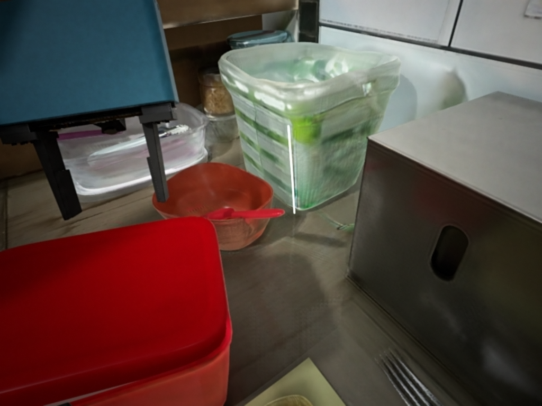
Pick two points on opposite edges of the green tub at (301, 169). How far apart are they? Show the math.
True size ≈ 20.5 cm
Edges: (239, 138), (390, 96)
Size in pixels = √((390 - 239)² + (138 - 96)²) = 157 px
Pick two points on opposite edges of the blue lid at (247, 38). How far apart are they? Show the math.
True size ≈ 10.6 cm
Edges: (226, 41), (286, 34)
Size in pixels = √((286 - 226)² + (41 - 34)²) = 60 px
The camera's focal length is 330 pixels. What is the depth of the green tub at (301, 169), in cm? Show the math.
Depth = focal length × true size / size in pixels = 330 × 20.5 / 157 = 43.1 cm
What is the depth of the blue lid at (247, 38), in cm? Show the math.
Depth = focal length × true size / size in pixels = 330 × 10.6 / 60 = 58.3 cm
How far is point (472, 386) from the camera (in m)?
0.259
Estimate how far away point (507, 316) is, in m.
0.210
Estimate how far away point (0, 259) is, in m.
0.229
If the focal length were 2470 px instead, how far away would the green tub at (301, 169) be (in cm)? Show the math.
Depth = focal length × true size / size in pixels = 2470 × 20.5 / 157 = 322.5 cm
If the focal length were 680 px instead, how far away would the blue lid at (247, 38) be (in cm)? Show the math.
Depth = focal length × true size / size in pixels = 680 × 10.6 / 60 = 120.1 cm
